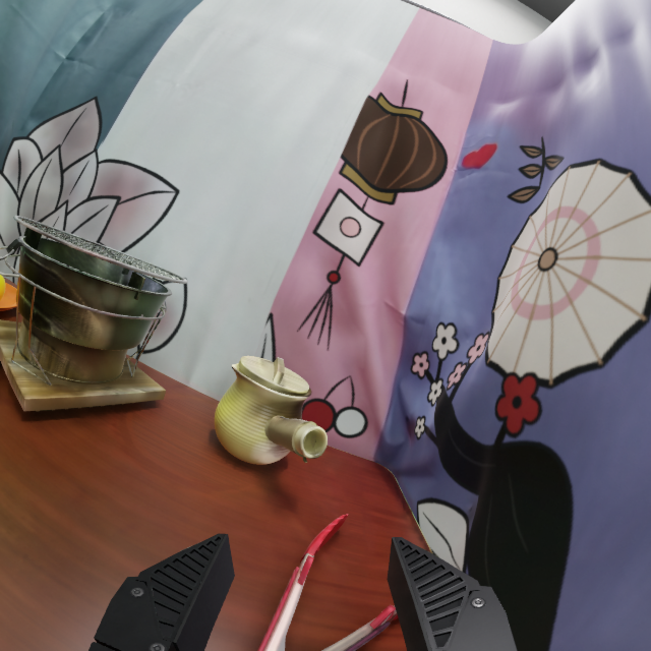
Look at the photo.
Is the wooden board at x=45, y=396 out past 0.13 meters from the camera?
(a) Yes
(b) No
(a) Yes
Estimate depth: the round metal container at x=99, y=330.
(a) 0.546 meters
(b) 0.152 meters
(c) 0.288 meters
(c) 0.288 meters
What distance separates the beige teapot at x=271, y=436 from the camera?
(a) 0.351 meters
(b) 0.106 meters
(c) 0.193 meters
(a) 0.351 meters
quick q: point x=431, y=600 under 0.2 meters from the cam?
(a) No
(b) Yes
(b) Yes
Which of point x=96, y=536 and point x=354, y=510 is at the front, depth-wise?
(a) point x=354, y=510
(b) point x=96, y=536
(b) point x=96, y=536
